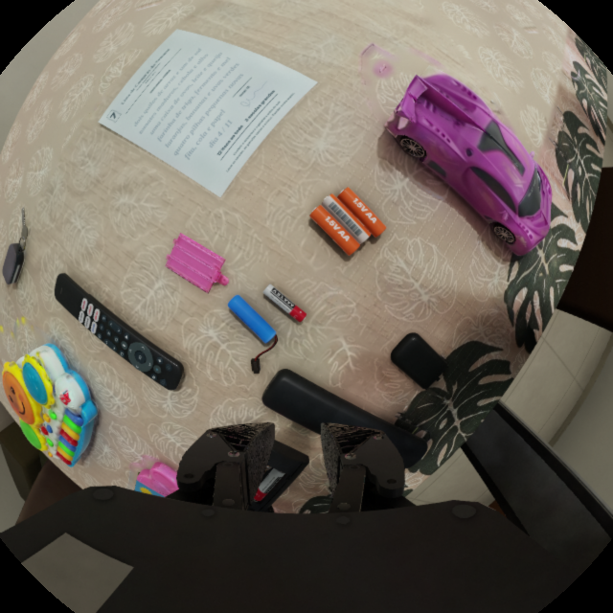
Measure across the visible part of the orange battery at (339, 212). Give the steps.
Real span: about 4.9 cm
Edges: (325, 197), (366, 239)
Span in the image = sqrt((366 - 325)^2 + (239 - 197)^2) = 59 px
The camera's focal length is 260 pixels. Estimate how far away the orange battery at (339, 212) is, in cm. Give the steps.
Depth = focal length * real span / span in the image = 260 * 4.9 / 59 = 21.6 cm
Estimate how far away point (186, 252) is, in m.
0.23
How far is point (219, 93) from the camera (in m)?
0.20
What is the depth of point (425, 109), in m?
0.17
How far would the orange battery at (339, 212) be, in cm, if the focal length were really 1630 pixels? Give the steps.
Depth = focal length * real span / span in the image = 1630 * 4.9 / 59 = 135.4 cm
